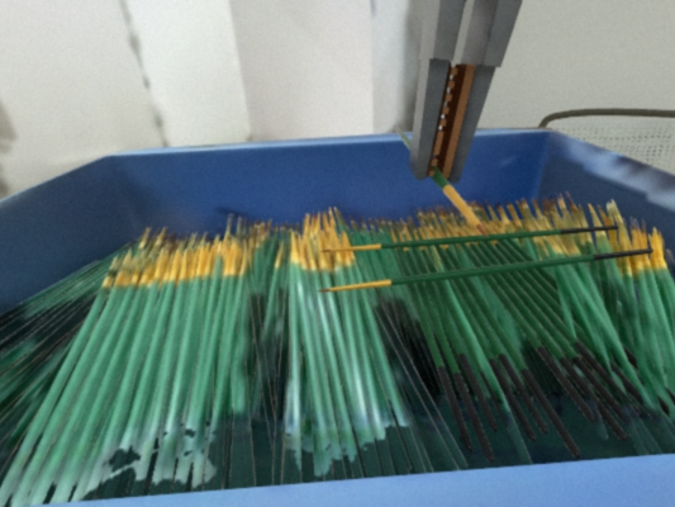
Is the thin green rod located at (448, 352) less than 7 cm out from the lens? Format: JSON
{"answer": false}
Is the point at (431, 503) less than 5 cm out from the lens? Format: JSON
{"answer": false}
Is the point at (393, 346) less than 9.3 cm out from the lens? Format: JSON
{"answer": false}
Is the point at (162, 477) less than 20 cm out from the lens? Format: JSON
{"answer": true}
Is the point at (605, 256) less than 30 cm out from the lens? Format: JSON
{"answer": true}
